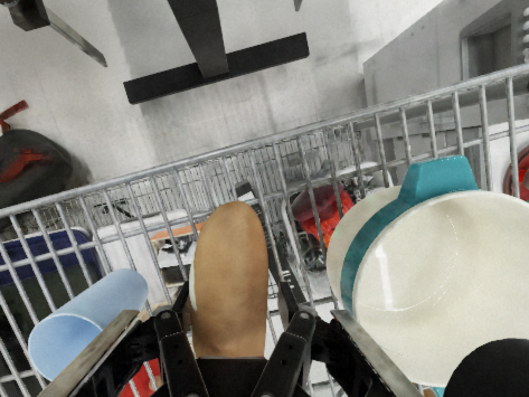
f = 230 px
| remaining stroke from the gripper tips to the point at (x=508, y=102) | 2cm. |
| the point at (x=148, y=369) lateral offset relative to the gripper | Left 8cm. |
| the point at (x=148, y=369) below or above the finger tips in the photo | Below. |
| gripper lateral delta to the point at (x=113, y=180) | Left 9cm. |
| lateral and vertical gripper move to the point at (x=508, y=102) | Right 21cm / up 14cm. |
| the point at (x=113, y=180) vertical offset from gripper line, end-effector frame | Up 8cm. |
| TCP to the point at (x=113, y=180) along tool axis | 1cm. |
